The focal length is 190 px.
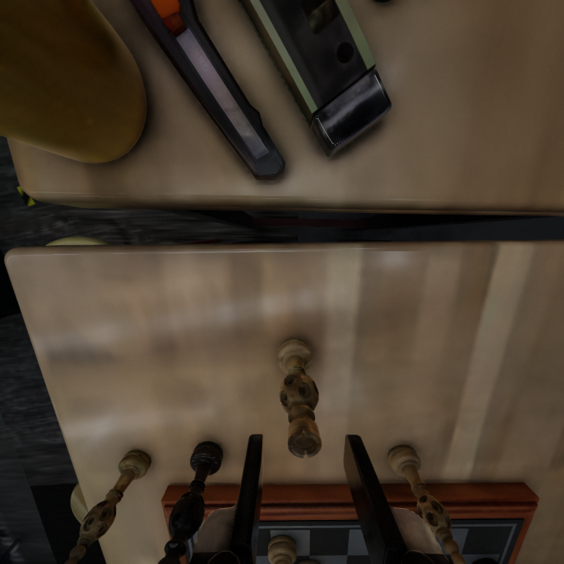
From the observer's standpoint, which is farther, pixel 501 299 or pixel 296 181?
pixel 501 299

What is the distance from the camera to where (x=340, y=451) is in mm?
195

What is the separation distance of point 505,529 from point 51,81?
46.8cm

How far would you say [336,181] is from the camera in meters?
0.14

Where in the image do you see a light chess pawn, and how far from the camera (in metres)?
(403, 465), 0.182 metres

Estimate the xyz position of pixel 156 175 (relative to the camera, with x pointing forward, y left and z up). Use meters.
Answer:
(0.136, 0.089, 0.075)

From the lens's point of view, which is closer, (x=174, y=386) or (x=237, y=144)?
(x=237, y=144)

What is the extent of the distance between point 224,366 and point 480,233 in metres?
1.55

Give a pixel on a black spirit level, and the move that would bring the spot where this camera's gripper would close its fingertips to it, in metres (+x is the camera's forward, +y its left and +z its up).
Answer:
(329, 79), offset (0.011, -0.016, 0.201)

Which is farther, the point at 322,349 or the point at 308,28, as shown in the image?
the point at 322,349

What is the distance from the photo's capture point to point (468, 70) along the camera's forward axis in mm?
122

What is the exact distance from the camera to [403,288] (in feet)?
0.51

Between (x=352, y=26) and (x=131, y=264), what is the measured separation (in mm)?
206

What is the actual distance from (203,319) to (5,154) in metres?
1.78

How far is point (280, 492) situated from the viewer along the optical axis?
7.81 inches

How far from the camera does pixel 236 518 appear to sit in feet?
0.22

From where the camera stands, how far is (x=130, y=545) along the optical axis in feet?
0.75

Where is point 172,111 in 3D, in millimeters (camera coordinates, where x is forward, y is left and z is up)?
(128, 73, 113)

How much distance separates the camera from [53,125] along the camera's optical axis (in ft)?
0.30
